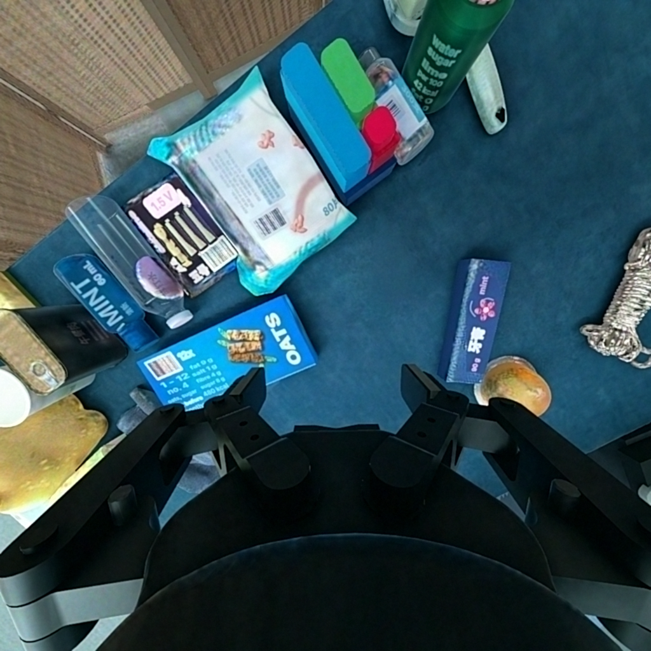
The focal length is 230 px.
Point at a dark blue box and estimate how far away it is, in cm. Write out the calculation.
Pixel: (458, 356)
Opposite edges: (461, 382), (485, 260)
Apparent size = √((485 − 461)² + (382 − 260)²) = 124 px
Physical size ≈ 16.0 cm
Distance from the camera = focal length × physical size / apparent size = 230 × 16.0 / 124 = 29.7 cm
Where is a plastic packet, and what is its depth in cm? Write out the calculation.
Pixel: (288, 227)
Opposite edges: (211, 216), (306, 149)
Apparent size = √((306 − 211)² + (216 − 149)²) = 116 px
Physical size ≈ 13.3 cm
Distance from the camera = focal length × physical size / apparent size = 230 × 13.3 / 116 = 26.4 cm
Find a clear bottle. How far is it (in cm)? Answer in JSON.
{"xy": [126, 253], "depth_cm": 26.5}
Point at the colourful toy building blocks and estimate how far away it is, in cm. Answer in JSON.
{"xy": [325, 105], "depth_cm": 20.9}
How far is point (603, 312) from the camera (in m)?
0.319
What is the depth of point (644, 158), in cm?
28.3
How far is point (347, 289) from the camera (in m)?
0.318
